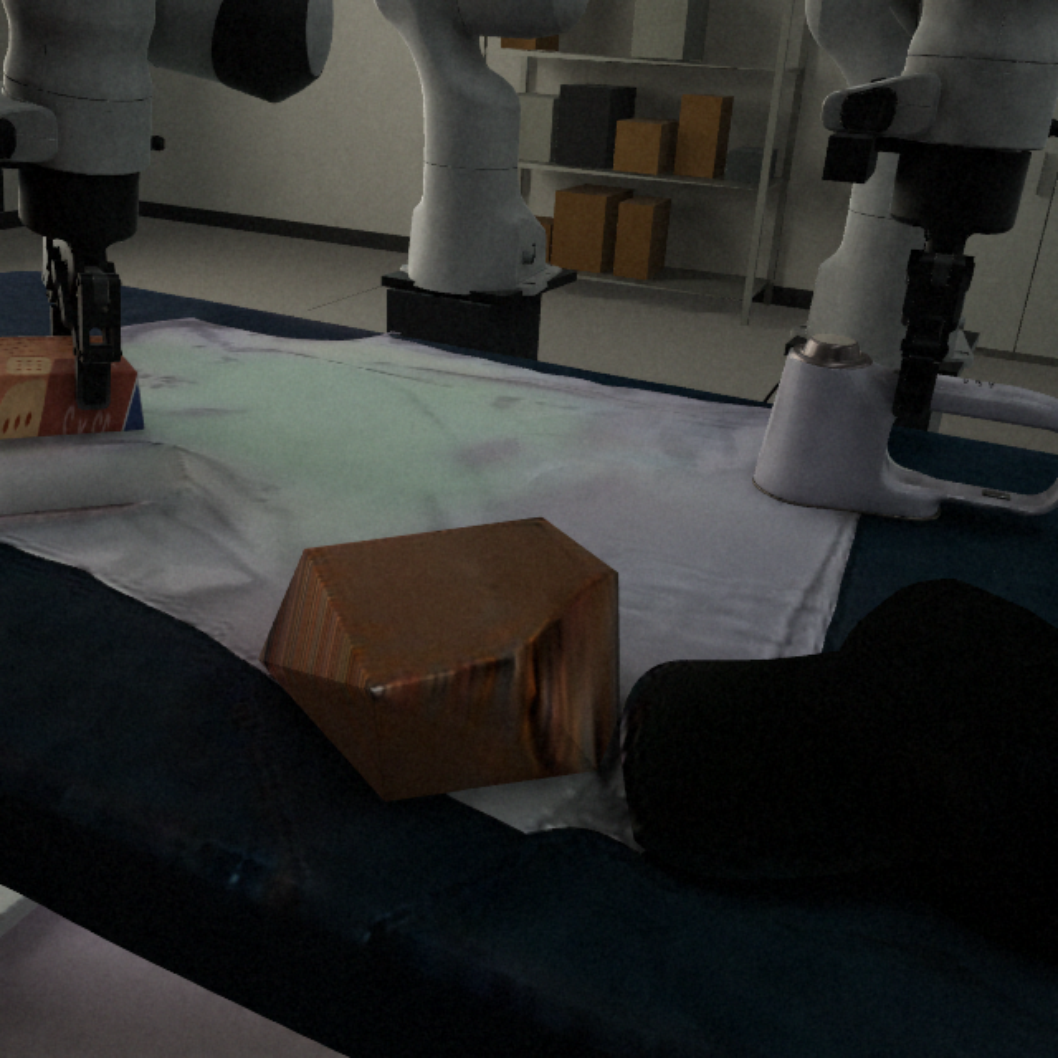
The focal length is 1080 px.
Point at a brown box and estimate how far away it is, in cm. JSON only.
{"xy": [457, 660], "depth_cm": 42.0}
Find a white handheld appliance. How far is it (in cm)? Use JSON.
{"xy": [834, 410], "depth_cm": 71.5}
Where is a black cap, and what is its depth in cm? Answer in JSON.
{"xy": [817, 774], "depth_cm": 41.4}
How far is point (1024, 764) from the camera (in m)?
0.375
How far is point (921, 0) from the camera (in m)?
0.658
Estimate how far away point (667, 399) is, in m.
0.946
